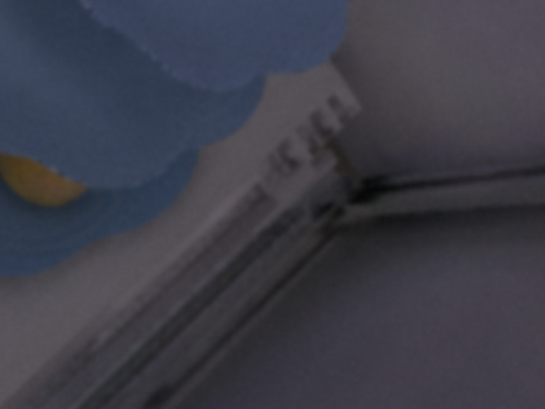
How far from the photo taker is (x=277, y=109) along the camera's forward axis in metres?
0.818

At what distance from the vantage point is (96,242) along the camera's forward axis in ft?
2.454

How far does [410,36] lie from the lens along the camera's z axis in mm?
812

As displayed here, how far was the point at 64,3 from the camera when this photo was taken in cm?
63.5

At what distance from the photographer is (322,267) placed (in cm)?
88.2

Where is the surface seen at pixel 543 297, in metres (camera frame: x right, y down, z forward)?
(0.127, 0.043, 0.692)

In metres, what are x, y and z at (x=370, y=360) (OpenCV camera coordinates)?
(0.049, 0.078, 0.740)

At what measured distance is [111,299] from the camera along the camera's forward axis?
75.1 centimetres

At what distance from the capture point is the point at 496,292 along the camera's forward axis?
725 mm

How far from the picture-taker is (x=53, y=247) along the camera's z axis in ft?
2.342

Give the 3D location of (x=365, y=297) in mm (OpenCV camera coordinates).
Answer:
(51, 51, 809)

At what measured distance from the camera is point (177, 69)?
1.724 feet
